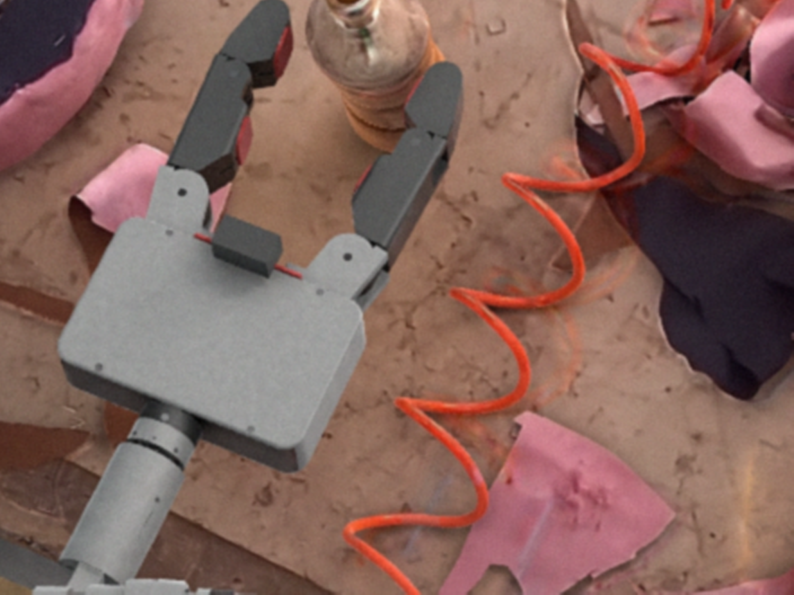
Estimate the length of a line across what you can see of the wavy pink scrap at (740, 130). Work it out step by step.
True span ≈ 5.4 cm
Opposite edges: (715, 162), (763, 102)
Span in the image = sqrt((763 - 715)^2 + (162 - 102)^2) = 77 px
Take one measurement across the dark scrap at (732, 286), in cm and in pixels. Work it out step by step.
True span ≈ 15.2 cm
Opposite edges: (685, 181), (772, 375)
Span in the image = sqrt((772 - 685)^2 + (375 - 181)^2) = 213 px
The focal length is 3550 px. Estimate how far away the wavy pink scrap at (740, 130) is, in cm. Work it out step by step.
Distance from the camera = focal length * true span / span in the image = 3550 * 5.4 / 77 = 249.0 cm
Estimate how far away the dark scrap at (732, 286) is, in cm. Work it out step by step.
Distance from the camera = focal length * true span / span in the image = 3550 * 15.2 / 213 = 253.3 cm
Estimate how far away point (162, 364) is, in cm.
229.6
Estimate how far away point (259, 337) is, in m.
2.298
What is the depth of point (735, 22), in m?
2.560
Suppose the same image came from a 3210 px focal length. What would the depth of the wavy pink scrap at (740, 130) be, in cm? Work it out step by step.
Distance from the camera = focal length * true span / span in the image = 3210 * 5.4 / 77 = 225.1 cm
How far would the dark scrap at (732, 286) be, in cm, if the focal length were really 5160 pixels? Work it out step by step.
Distance from the camera = focal length * true span / span in the image = 5160 * 15.2 / 213 = 368.2 cm
